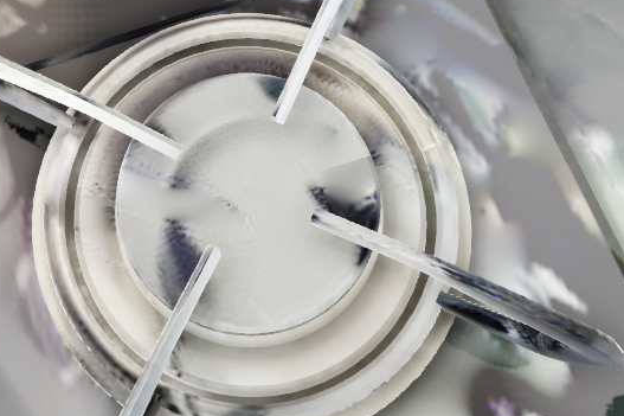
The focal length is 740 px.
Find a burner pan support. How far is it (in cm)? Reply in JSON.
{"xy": [560, 327], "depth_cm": 16.7}
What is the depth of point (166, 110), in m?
0.210
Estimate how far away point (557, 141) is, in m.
0.227
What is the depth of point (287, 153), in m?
0.203
